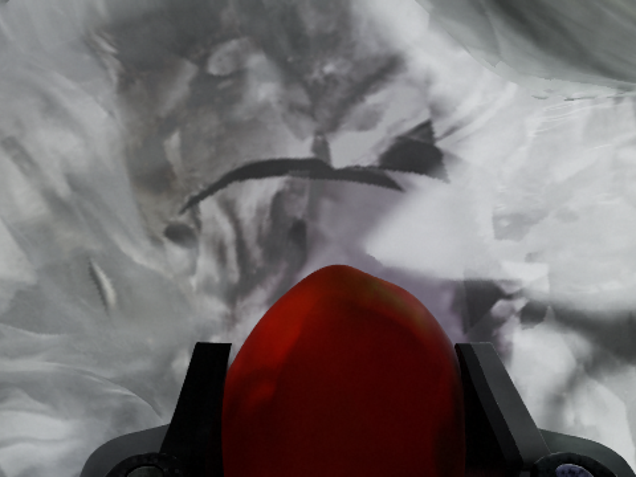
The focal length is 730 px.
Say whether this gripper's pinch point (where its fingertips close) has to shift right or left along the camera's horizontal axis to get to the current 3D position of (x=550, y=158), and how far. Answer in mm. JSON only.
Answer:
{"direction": "right", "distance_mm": 41}

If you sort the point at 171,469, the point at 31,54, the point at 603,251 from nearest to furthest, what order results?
the point at 171,469
the point at 31,54
the point at 603,251

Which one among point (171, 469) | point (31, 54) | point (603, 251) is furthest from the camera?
point (603, 251)

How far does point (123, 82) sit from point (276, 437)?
0.243ft

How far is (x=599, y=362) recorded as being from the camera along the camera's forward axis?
16.2 cm

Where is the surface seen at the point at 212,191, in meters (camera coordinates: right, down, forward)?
(-0.021, -0.009, 0.145)

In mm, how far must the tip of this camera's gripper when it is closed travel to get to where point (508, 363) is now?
41

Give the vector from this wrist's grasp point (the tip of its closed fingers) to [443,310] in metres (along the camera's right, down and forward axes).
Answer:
(0.022, -0.013, 0.013)

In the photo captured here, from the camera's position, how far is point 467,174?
143 mm

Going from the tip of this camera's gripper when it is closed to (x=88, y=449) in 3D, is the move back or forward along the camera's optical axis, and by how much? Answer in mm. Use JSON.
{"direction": "forward", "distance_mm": 26}

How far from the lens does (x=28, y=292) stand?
15.1 cm

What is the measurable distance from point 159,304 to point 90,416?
0.034 metres

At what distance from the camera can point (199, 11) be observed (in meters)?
0.129

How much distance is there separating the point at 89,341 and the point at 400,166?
0.076 meters

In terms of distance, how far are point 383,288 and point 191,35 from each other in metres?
0.059

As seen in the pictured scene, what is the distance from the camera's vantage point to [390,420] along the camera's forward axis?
113 mm

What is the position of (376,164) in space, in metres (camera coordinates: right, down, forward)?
(0.012, -0.015, 0.144)

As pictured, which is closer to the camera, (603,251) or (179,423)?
(179,423)

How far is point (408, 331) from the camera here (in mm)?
123

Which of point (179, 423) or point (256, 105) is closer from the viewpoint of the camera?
point (179, 423)

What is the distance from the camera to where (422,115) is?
5.43 inches

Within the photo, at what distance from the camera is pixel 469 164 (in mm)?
142

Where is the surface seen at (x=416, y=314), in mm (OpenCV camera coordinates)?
(17, 13, 128)

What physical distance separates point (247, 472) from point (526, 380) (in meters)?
0.076

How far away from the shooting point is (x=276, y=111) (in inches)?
5.55

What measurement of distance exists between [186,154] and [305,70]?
2.8 centimetres
